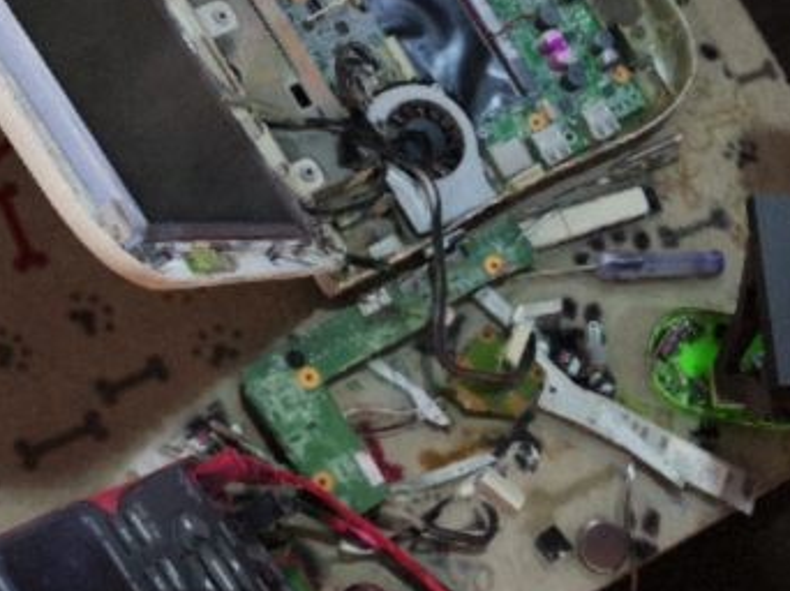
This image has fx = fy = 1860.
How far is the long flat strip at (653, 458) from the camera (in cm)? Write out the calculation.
Physical size ≈ 4.0 cm
Endpoints: (600, 415), (683, 482)
Apparent size = √((683 − 600)² + (482 − 415)²) = 107 px
Depth = focal length × physical size ÷ apparent size = 1860 × 4.0 ÷ 107 = 69.5 cm
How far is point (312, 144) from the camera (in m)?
0.656
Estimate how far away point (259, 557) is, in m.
0.594
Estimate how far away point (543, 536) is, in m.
0.672
